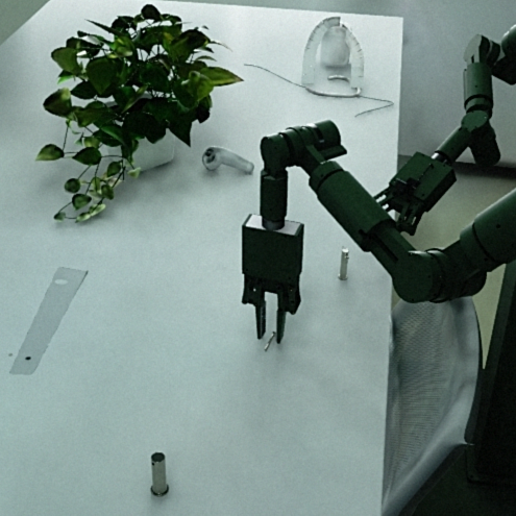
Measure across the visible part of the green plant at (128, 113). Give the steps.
True size ≈ 34.4 cm
Edge pixels: (73, 36), (163, 163)
Size in the image = sqrt((163 - 73)^2 + (163 - 36)^2) = 156 px
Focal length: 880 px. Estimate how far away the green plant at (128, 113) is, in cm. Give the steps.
Distance = focal length * true size / size in the image = 880 * 34.4 / 156 = 194.1 cm
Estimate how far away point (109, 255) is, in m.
1.720
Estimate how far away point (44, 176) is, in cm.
196.9
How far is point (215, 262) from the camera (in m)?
1.718
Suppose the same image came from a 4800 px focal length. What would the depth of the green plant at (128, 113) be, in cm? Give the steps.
Distance = focal length * true size / size in the image = 4800 * 34.4 / 156 = 1058.5 cm
